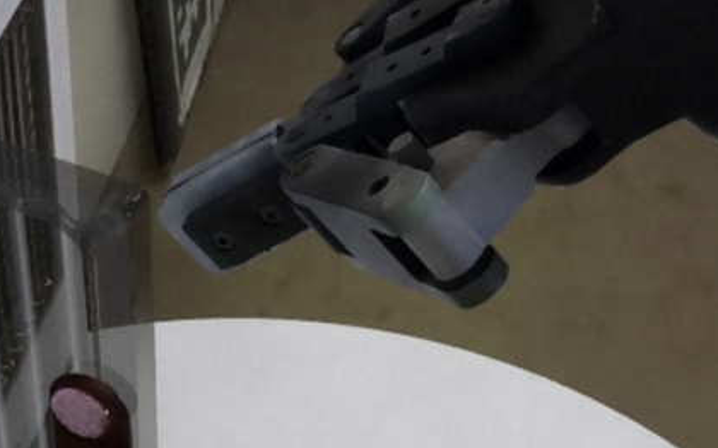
What is the depth separation between the point at x=667, y=74 and the point at x=253, y=228, the farther of the two (millimetres)? Format: JSON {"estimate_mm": 78}
Need depth of the point at x=406, y=418 from the camera. (Unit: millimetres) Format: JSON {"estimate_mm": 1389}
How far away from the viewer does the point at x=684, y=60 sit (millimetres)? Format: JSON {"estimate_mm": 319}
Depth of the point at x=689, y=31 from the viewer (millimetres)? Format: JSON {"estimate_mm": 316}
